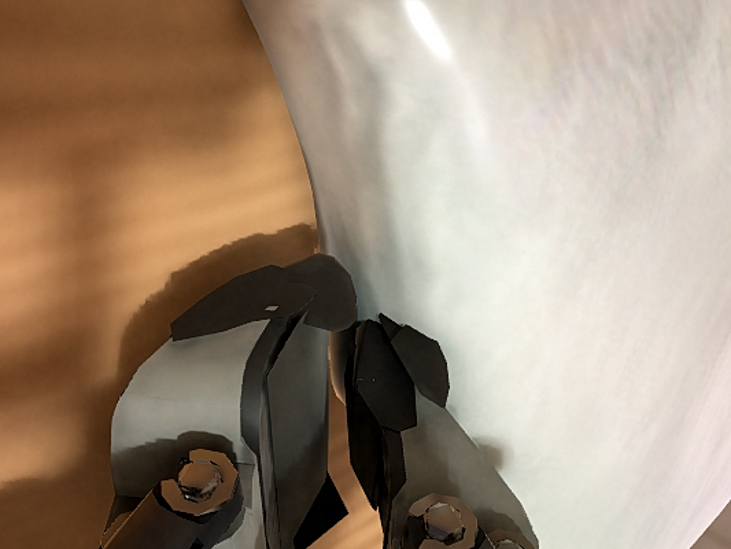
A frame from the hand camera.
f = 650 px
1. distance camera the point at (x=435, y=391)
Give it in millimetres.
Around 102 mm.
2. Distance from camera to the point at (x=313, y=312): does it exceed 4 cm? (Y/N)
Y
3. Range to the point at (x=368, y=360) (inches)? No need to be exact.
About 4 in.
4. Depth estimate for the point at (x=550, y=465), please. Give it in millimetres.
128 mm, roughly.
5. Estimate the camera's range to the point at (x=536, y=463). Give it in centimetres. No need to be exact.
Somewhere near 13 cm.
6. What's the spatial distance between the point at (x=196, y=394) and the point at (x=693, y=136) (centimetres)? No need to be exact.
Around 10 cm.
